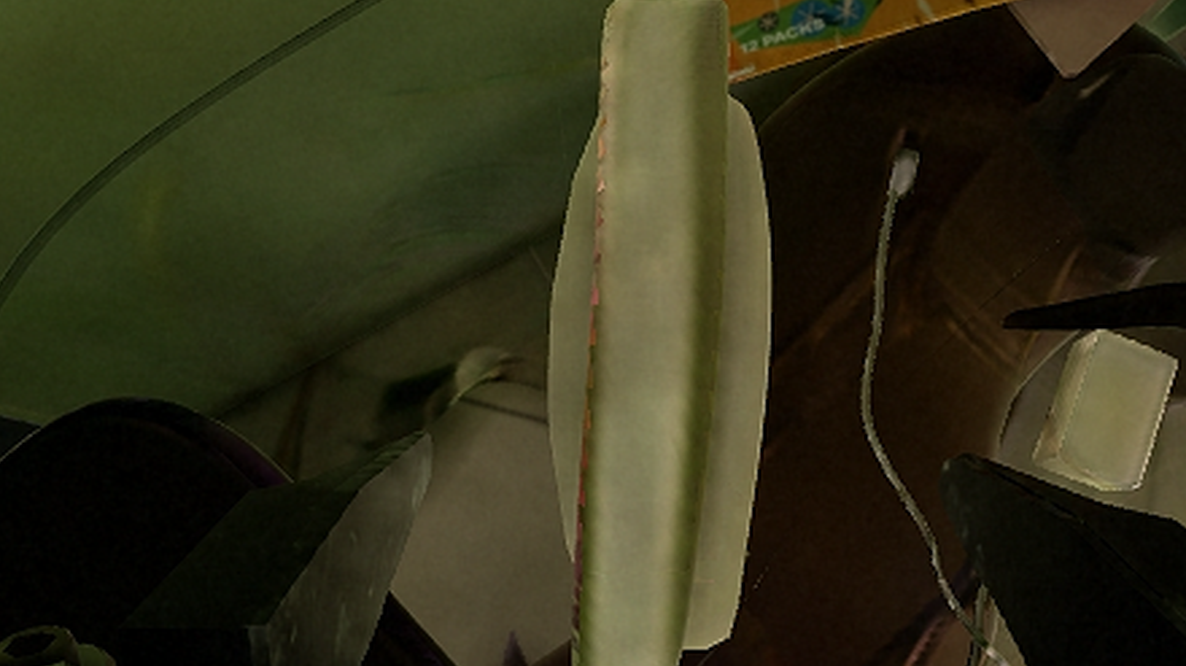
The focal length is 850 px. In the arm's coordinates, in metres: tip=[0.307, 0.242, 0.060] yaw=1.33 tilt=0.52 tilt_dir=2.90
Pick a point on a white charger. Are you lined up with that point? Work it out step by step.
White charger: at (1103, 411)
Going straight down, the gripper lands at: (675, 464)
Offset right in the picture: about 0.188 m
Offset up in the picture: about 0.050 m
Picture right, in the arm's axes = (cos(yaw), sin(yaw)) = (cos(1.33), sin(1.33)) = (0.238, 0.971)
Picture up, in the arm's axes = (-sin(yaw), cos(yaw)) = (-0.971, 0.238)
Move = offset right * picture right + offset up * picture up = 0.188 * (0.238, 0.971) + 0.050 * (-0.971, 0.238) = (-0.004, 0.194) m
Target = tip + move = (0.307, 0.242) + (-0.004, 0.194) = (0.303, 0.436) m
Distance to move = sqrt((-0.004)^2 + 0.194^2) = 0.194 m
Lined up (within 0.02 m)? 0.194 >= 0.02, so no
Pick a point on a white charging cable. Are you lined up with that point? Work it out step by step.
White charging cable: at (907, 160)
Going straight down, the gripper lands at: (675, 464)
Offset right in the picture: about 0.117 m
Offset up in the picture: about 0.167 m
Picture right, in the arm's axes = (cos(yaw), sin(yaw)) = (cos(1.33), sin(1.33)) = (0.238, 0.971)
Picture up, in the arm's axes = (-sin(yaw), cos(yaw)) = (-0.971, 0.238)
Move = offset right * picture right + offset up * picture up = 0.117 * (0.238, 0.971) + 0.167 * (-0.971, 0.238) = (-0.134, 0.153) m
Target = tip + move = (0.307, 0.242) + (-0.134, 0.153) = (0.173, 0.395) m
Distance to move = sqrt((-0.134)^2 + 0.153^2) = 0.203 m
Lined up (within 0.02 m)? 0.203 >= 0.02, so no
